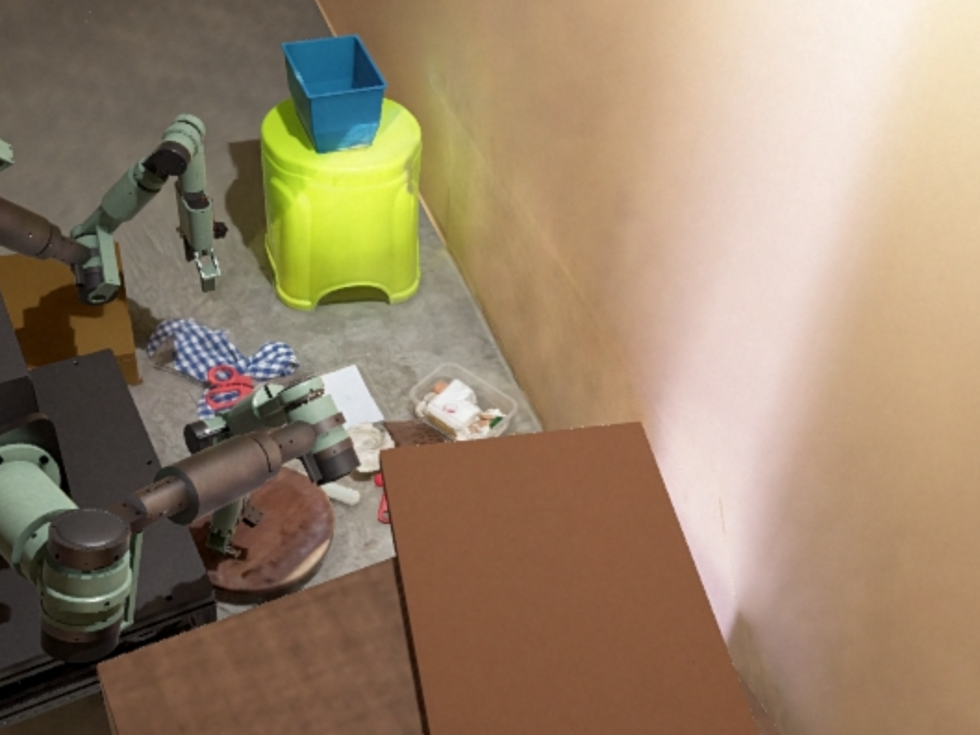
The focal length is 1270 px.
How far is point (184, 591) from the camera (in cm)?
178.1
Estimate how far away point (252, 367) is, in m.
2.541
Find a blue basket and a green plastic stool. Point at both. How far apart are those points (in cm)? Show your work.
Blue basket: pixel (315, 71), depth ≈ 264.2 cm
Green plastic stool: pixel (358, 239), depth ≈ 266.2 cm
Gap in the image plane ≈ 36.0 cm
Depth gap = 266.2 − 264.2 = 2.0 cm
Straight-line distance = √(gap in the image plane² + depth gap²) = √(36.0² + 2.0²) = 36.1 cm
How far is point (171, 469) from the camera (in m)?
1.490
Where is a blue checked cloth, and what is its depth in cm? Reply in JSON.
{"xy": [171, 345], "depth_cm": 258.5}
